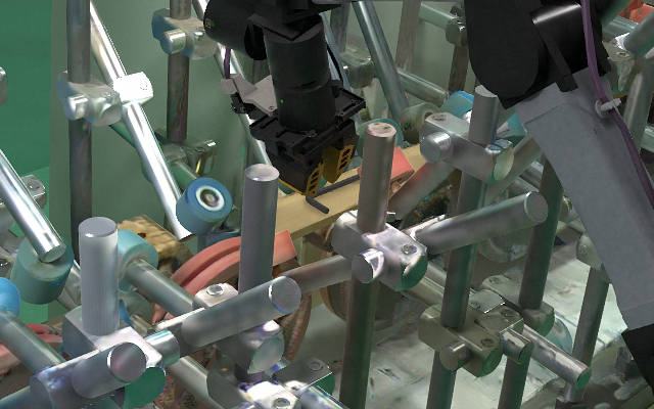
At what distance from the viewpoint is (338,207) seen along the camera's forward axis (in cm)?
121.0

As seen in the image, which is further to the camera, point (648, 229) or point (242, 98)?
point (242, 98)

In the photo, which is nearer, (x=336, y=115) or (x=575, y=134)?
(x=575, y=134)

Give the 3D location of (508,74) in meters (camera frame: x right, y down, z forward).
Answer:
(0.136, -0.098, 0.856)

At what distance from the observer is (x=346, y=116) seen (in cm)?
111.5

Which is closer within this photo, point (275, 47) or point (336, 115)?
point (275, 47)

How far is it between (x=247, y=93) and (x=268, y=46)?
0.12 metres

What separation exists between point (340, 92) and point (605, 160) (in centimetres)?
32.8

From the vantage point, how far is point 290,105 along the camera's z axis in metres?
1.08

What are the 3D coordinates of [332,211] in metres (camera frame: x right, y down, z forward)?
(0.006, 0.007, 1.202)

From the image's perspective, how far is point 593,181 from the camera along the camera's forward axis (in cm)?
85.9

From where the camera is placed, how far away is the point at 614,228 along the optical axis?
859 mm

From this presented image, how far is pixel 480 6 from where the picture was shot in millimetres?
854

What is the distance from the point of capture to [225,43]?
1.10m

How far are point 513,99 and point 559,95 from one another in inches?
1.64

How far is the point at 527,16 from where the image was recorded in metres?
0.84

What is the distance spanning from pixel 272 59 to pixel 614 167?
35.4 cm
